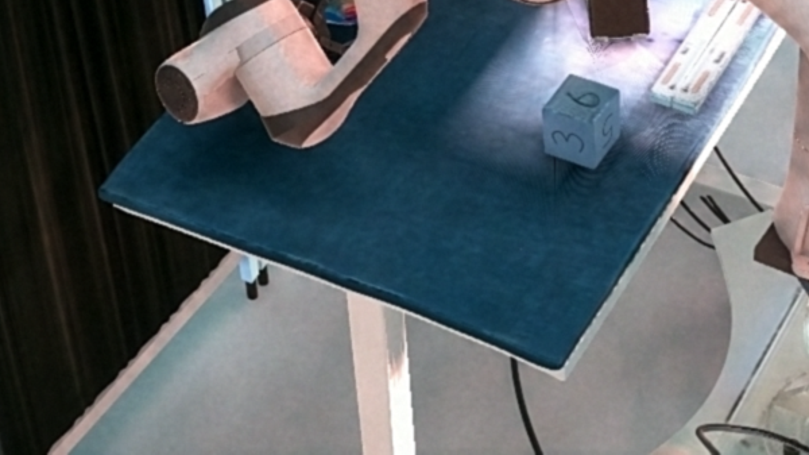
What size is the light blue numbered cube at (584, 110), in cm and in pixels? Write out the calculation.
Real span: about 9.8 cm
Edges: (568, 160), (594, 81)
Span in the image = sqrt((594 - 568)^2 + (160 - 81)^2) = 83 px
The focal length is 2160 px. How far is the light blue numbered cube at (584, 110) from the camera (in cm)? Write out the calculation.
Depth = focal length * real span / span in the image = 2160 * 9.8 / 83 = 255.0 cm
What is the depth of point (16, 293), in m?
2.848
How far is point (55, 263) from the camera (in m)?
2.909
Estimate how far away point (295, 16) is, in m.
2.382
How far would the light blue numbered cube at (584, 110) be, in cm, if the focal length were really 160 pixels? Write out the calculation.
Depth = focal length * real span / span in the image = 160 * 9.8 / 83 = 18.9 cm
